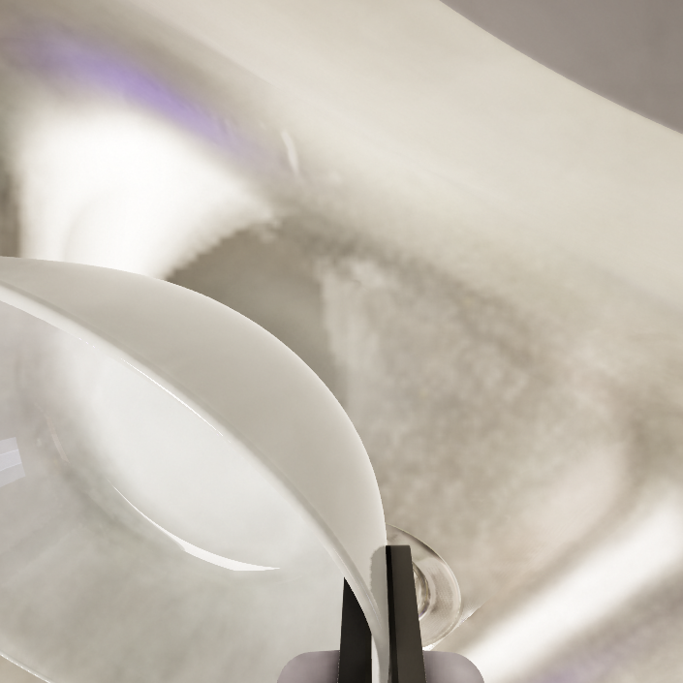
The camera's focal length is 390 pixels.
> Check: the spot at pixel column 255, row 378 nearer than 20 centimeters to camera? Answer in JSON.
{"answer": true}
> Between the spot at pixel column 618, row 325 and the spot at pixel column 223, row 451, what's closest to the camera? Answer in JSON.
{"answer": "spot at pixel column 618, row 325"}
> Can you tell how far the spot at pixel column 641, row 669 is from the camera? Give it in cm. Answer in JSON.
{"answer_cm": 12.2}
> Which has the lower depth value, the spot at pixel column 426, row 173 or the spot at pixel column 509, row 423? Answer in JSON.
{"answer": "spot at pixel column 426, row 173"}
